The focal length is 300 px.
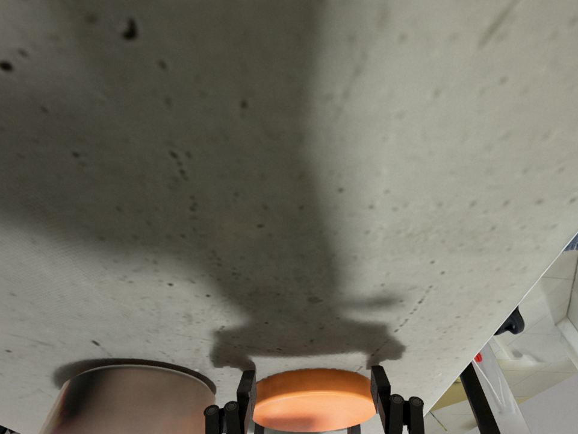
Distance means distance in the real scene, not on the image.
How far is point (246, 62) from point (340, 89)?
0.024 metres

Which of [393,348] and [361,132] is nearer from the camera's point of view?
[361,132]

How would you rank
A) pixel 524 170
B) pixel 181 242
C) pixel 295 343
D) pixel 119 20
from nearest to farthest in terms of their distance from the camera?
pixel 119 20 < pixel 524 170 < pixel 181 242 < pixel 295 343

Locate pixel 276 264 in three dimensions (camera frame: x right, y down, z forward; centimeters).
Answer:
(-0.5, 1.9, 12.4)

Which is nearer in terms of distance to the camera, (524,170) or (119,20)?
(119,20)

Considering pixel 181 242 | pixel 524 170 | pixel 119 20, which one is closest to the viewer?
pixel 119 20

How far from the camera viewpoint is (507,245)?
11.3cm

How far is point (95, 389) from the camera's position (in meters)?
0.171

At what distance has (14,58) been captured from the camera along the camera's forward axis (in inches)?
2.98

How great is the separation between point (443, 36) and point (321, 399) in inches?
7.82

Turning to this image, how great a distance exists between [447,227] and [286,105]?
73 millimetres

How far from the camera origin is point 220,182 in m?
0.097

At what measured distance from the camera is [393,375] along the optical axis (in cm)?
20.0

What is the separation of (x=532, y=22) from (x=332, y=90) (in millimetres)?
47

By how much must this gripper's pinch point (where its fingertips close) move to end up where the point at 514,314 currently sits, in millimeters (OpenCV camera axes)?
(878, 285, 937)

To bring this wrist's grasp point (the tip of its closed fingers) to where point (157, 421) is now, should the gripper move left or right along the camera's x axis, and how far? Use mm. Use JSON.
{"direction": "left", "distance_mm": 83}

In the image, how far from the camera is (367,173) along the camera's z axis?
0.306 feet

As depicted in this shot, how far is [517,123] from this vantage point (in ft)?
0.263

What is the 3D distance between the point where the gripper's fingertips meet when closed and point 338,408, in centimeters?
3.9

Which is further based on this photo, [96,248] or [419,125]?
[96,248]

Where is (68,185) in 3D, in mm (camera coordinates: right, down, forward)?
(-67, -10, 100)

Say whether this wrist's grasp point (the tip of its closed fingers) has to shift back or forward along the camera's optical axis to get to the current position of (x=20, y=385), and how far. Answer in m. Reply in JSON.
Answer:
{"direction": "forward", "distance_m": 0.025}

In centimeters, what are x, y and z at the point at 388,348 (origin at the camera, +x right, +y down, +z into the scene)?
(5.9, 7.7, 17.3)

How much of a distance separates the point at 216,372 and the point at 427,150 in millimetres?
182

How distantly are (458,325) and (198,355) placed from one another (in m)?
0.146

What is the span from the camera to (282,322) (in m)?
0.154

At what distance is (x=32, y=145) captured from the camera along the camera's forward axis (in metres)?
0.091
